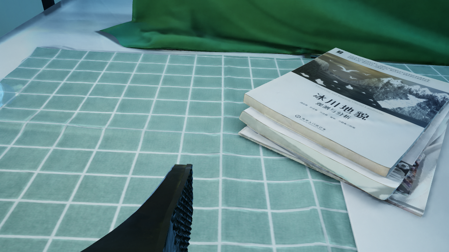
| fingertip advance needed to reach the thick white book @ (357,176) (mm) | 182 |
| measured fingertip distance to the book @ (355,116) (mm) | 306 |
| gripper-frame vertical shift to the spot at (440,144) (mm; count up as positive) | -121 |
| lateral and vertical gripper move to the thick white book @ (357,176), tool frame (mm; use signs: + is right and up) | +99, -115 |
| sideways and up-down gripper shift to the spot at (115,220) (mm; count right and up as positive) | -132, -133 |
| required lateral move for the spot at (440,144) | right |
